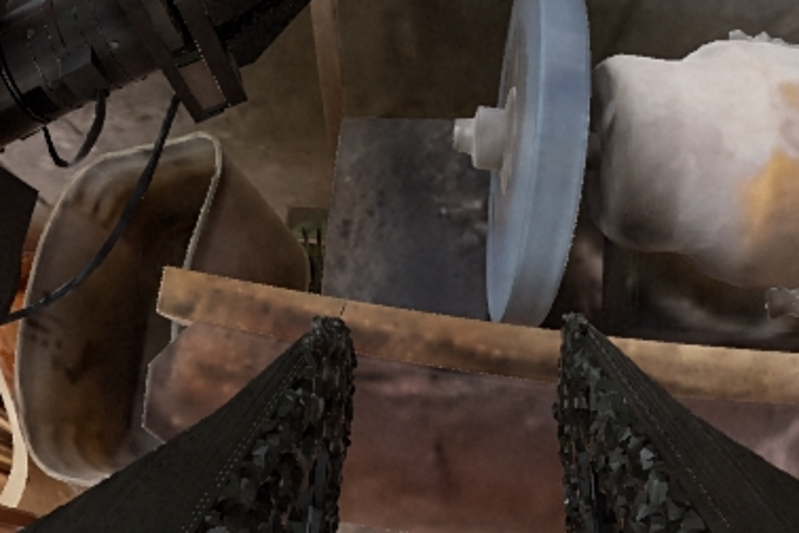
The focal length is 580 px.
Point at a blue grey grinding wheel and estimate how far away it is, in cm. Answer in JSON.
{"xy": [523, 244], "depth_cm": 16.3}
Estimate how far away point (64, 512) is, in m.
0.04
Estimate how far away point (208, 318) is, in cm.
15.2
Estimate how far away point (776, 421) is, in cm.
14.8
